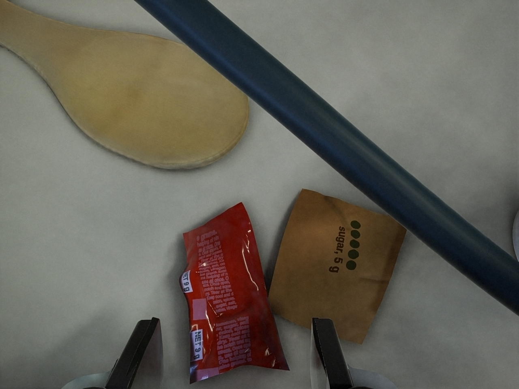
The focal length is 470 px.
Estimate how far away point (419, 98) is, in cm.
22.4
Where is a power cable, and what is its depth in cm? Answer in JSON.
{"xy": [303, 118], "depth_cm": 8.6}
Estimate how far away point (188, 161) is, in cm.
20.6
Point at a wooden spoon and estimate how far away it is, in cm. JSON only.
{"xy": [189, 118], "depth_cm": 21.7}
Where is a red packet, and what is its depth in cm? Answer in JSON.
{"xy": [223, 316], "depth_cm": 17.5}
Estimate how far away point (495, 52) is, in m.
0.234
